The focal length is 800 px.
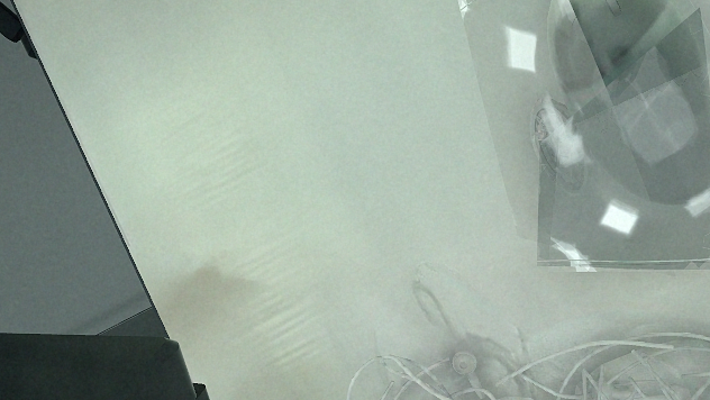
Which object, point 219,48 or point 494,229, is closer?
point 494,229

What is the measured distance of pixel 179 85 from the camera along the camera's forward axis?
465 mm

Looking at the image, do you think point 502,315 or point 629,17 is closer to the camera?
point 629,17

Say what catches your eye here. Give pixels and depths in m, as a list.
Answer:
- transparent plastic sheet [642,216]: 0.376 m

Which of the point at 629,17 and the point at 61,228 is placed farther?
the point at 61,228

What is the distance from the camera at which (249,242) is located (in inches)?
17.97

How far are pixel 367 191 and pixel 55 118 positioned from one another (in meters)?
1.006

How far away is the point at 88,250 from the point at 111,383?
1.145m

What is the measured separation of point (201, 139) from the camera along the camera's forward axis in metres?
0.462

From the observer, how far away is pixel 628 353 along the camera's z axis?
413 millimetres

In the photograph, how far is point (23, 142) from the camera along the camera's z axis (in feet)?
4.345

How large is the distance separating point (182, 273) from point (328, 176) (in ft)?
0.337

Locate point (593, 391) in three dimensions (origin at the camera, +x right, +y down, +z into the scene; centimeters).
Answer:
(12.1, 9.7, 40.3)

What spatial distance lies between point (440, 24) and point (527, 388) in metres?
0.200

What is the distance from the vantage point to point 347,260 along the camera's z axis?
1.458ft

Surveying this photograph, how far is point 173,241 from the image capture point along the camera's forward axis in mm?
466

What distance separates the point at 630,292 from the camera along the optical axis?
41.2cm

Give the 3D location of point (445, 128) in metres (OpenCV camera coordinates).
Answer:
(0.049, -0.039, 0.432)
